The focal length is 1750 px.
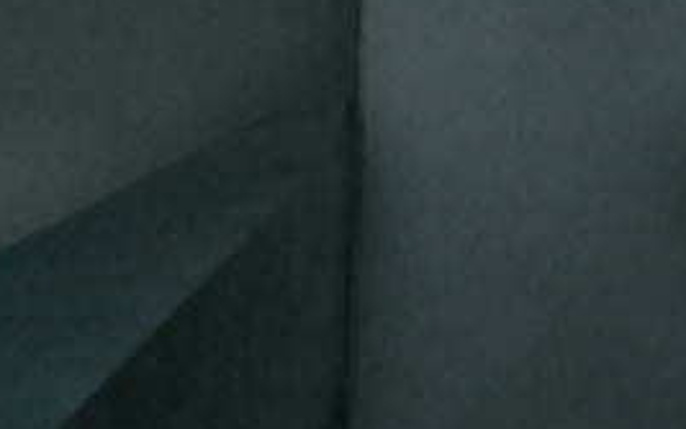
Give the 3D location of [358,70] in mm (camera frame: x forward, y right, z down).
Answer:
(92, 1, -8)

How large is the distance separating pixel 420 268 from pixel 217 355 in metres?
0.024

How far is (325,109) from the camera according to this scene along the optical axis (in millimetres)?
90

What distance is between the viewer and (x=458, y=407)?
0.282 ft

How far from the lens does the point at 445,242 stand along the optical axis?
8.8 centimetres

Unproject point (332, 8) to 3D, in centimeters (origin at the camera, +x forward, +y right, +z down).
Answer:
(10.9, -0.1, -1.3)

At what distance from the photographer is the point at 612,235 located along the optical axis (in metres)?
0.088

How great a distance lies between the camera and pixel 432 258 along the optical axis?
0.289ft

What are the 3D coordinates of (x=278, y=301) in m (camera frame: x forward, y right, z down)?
(0.074, -0.003, 0.004)

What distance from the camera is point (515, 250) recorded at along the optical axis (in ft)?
0.288

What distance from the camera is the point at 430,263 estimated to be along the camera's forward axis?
0.289 ft

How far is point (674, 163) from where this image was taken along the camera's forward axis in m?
0.088

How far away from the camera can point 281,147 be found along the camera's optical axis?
0.082m
